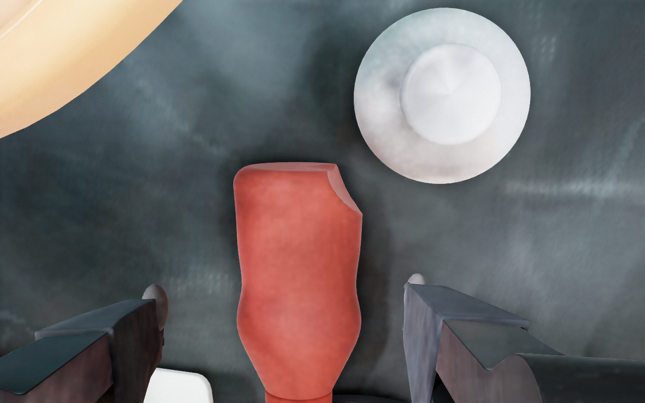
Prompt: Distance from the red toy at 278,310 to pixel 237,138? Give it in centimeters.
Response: 4.9

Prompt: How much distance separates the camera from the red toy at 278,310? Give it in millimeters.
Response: 154

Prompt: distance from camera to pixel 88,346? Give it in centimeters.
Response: 10.1

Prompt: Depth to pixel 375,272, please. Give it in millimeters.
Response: 178

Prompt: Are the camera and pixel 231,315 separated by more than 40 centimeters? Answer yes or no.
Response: no

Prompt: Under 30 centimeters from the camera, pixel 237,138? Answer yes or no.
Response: yes

